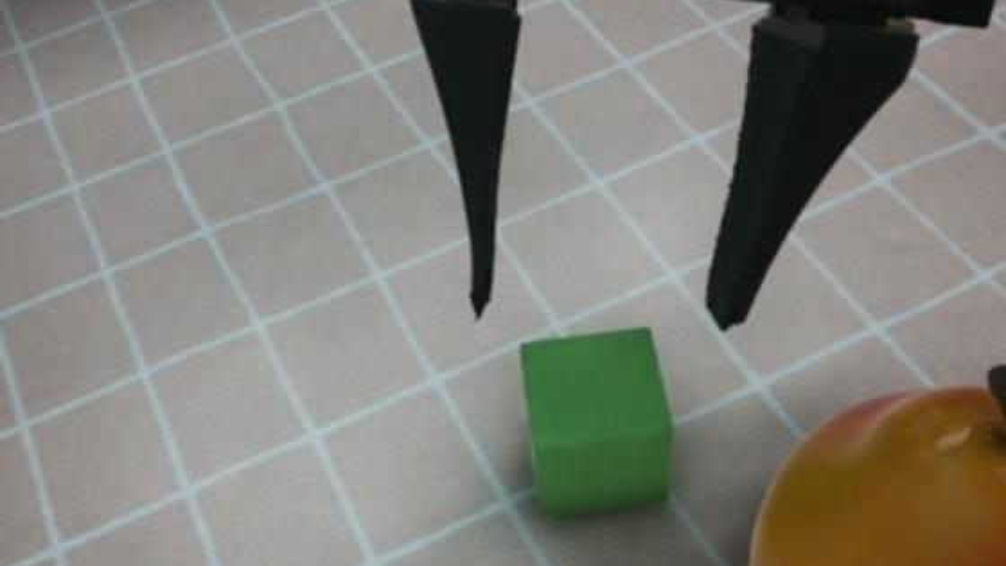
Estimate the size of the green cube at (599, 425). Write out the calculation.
True span ≈ 4.5 cm
Opposite edges: (588, 334), (610, 508)
Span in pixels = sqrt((610 - 588)^2 + (508 - 334)^2) = 175 px
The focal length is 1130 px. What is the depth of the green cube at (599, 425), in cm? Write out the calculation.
Distance from the camera = focal length * true span / span in pixels = 1130 * 4.5 / 175 = 29.1 cm
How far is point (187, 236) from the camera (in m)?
0.375
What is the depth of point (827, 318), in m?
0.322
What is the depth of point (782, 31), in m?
0.256
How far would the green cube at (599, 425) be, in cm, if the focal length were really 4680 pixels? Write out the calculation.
Distance from the camera = focal length * true span / span in pixels = 4680 * 4.5 / 175 = 120.3 cm
